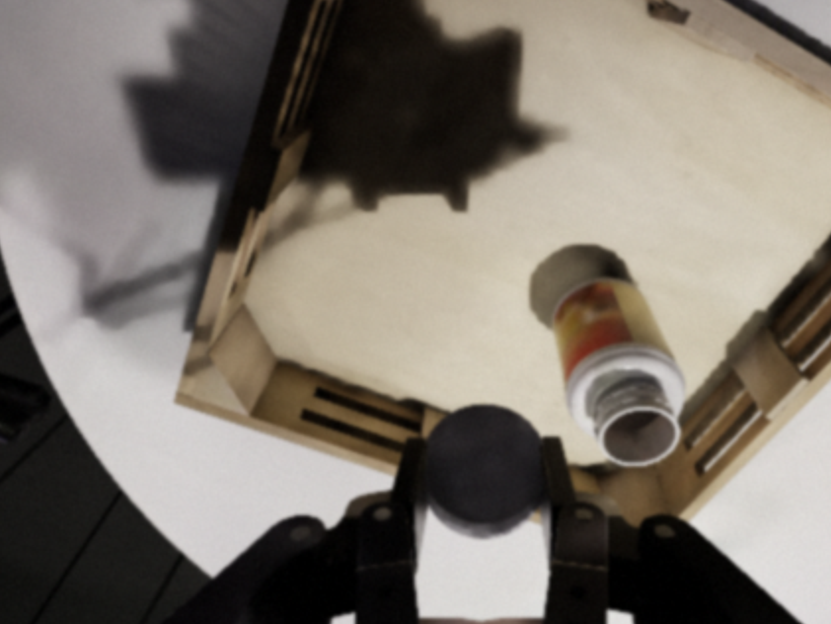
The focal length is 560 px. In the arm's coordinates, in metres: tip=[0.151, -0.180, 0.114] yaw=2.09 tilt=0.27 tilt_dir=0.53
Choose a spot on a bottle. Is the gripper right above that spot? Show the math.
Bottle: pixel (610, 407)
Where the gripper would land: (485, 266)
Offset right in the image ≈ 0.054 m
Offset up in the image ≈ -0.019 m
Image right, in the arm's axes = (cos(yaw), sin(yaw)) = (cos(2.09), sin(2.09)) = (-0.496, 0.868)
Image up, in the arm's axes = (-sin(yaw), cos(yaw)) = (-0.868, -0.496)
Move = offset right · image right + offset up · image up = 0.054 · (-0.496, 0.868) + (-0.019) · (-0.868, -0.496) = (-0.010, 0.056) m
Target = tip + move = (0.151, -0.180) + (-0.010, 0.056) = (0.141, -0.124) m
Distance to move = √((-0.010)² + 0.056²) = 0.057 m
Lined up (within 0.02 m)? 0.057 ≥ 0.02, so no
